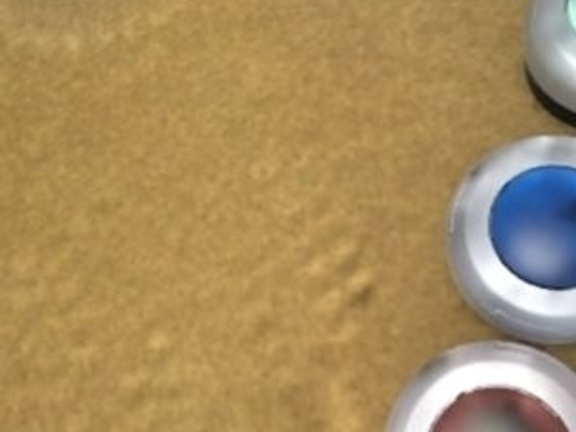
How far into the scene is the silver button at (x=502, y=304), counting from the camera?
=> roughly 6.3 in
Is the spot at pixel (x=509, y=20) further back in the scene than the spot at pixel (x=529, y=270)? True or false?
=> true
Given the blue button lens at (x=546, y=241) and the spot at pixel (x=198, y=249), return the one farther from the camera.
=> the spot at pixel (x=198, y=249)
